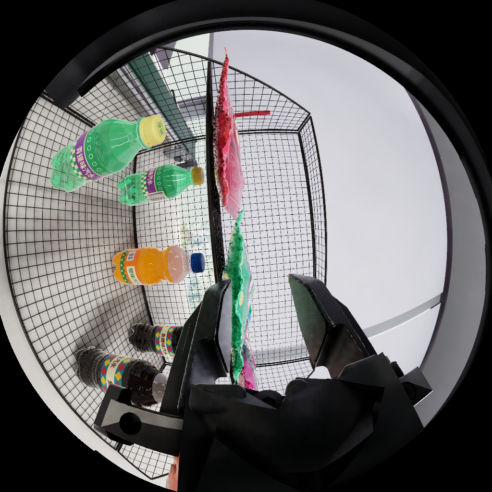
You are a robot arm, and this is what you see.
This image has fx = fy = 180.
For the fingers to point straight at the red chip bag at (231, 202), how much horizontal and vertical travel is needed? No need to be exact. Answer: 0.02 m left and 0.03 m up
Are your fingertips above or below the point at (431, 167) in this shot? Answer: Below
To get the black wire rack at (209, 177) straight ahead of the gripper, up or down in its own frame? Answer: Up
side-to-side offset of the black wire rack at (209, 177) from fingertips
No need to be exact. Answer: 0.03 m left
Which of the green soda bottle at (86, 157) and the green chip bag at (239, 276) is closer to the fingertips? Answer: The green chip bag
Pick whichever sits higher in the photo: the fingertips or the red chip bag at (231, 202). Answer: The red chip bag at (231, 202)
